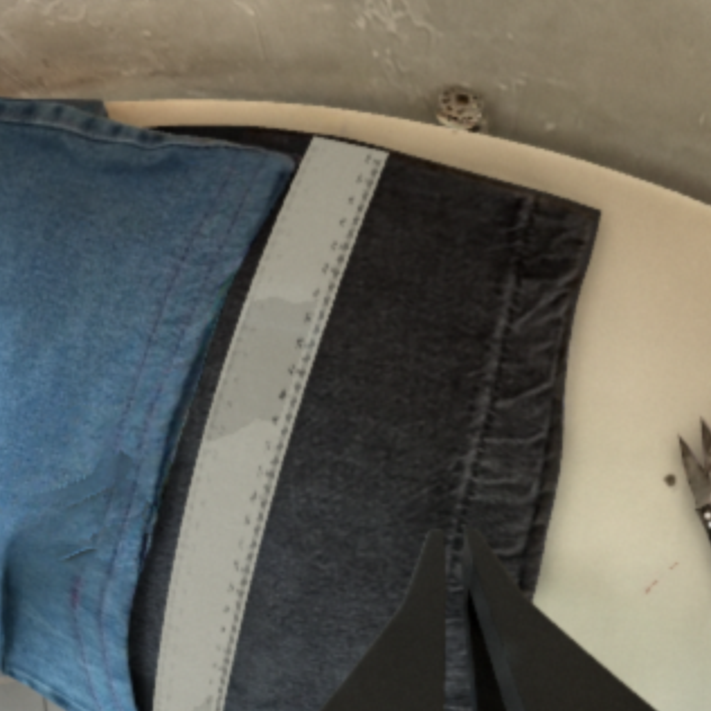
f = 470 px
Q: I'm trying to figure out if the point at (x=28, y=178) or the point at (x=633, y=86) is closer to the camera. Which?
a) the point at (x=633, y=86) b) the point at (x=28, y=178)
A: a
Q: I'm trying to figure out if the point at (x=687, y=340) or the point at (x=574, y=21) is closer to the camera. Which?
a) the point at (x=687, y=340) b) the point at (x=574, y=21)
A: b
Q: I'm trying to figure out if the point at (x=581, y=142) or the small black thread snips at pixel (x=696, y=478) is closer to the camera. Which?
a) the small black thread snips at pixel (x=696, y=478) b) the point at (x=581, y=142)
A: a
